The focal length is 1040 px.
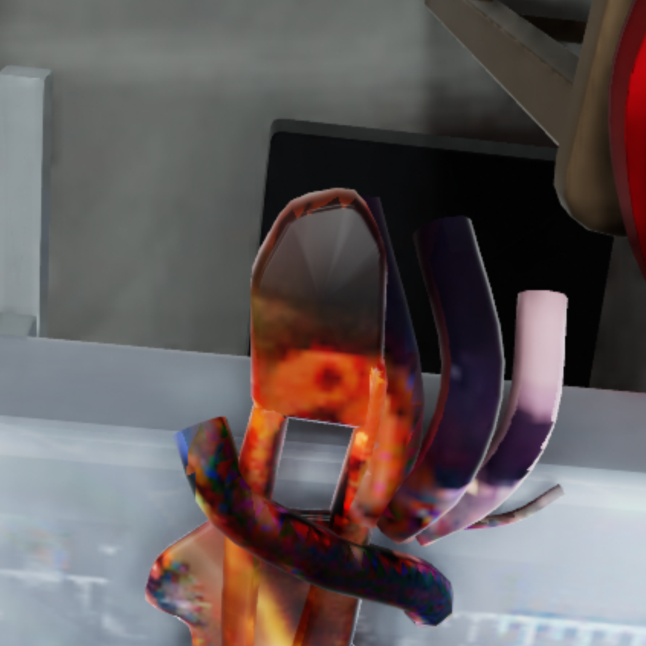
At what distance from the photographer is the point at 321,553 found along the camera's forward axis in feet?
0.54

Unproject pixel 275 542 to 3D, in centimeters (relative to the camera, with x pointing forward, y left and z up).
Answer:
(16.3, 0.7, -3.5)

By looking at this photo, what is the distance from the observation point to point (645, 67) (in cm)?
34.8

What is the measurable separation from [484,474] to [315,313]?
40mm

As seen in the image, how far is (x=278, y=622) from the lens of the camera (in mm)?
179

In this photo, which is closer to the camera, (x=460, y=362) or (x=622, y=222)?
(x=460, y=362)

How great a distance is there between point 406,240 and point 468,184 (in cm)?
6.9

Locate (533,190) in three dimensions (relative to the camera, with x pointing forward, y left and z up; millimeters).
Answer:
(883, -177, 112)

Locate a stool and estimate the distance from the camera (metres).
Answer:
[535, 61], 0.518 metres

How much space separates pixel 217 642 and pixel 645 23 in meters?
0.26

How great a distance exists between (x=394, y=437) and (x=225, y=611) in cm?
4.4

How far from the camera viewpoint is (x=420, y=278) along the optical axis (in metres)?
0.89

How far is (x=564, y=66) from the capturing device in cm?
50.1

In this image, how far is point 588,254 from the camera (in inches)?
35.31

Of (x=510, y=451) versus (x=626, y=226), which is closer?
(x=510, y=451)

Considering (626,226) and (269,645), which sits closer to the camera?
(269,645)

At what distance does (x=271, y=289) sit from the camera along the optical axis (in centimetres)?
15.1

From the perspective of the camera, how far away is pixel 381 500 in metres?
0.17
